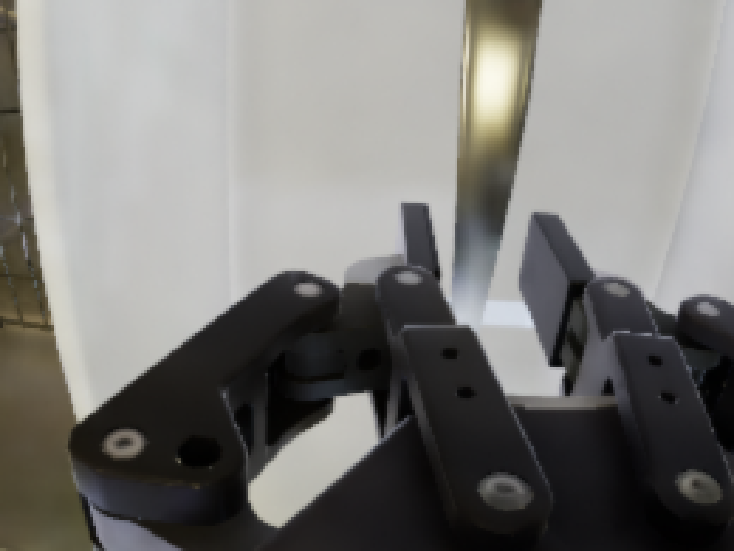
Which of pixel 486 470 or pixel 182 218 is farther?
pixel 182 218

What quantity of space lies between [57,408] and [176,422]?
0.447 metres

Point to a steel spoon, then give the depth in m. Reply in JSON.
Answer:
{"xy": [498, 120], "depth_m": 0.151}

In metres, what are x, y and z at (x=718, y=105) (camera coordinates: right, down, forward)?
(0.181, -0.084, 0.308)

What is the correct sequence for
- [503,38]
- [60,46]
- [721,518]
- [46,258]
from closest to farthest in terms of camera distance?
[721,518] < [503,38] < [60,46] < [46,258]

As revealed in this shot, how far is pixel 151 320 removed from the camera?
33.5 cm

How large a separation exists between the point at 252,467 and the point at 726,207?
0.278 metres

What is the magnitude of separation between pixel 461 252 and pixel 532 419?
71 millimetres

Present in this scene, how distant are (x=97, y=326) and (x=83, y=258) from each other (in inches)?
1.41

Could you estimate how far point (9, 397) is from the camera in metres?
0.480

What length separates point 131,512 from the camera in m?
0.079

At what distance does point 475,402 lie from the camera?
3.42 inches

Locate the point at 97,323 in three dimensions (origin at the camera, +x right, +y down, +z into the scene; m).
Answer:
(-0.120, 0.022, 0.286)

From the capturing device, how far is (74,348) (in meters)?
0.275

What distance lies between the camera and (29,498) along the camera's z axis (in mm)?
396

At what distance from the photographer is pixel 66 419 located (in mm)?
461

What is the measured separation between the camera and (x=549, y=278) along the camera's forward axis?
5.82 inches
